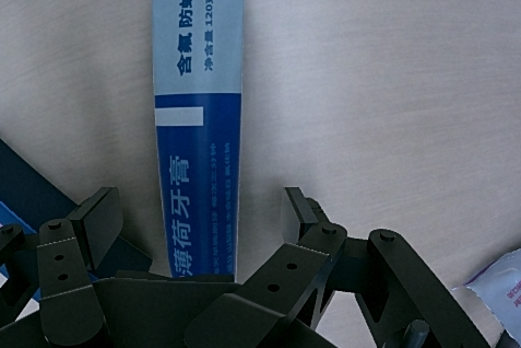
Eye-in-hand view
| Wrist-cam up/down from the gripper axis toward the spot at pixel (196, 69) | up |
| forward gap from fingertips along the gripper's axis to the spot at pixel (196, 69) | 0.7cm |
